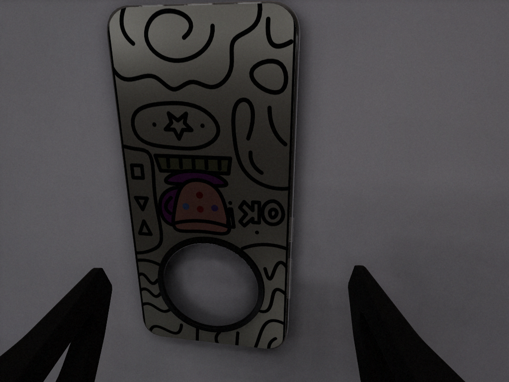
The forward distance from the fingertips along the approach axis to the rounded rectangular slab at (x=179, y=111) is 6.2 cm.
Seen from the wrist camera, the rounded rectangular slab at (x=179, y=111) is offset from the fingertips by 2.3 cm left.
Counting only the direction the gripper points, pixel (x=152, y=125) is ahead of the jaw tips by 6.1 cm.
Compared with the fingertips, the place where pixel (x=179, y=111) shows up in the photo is higher.
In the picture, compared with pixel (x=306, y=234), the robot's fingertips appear lower.
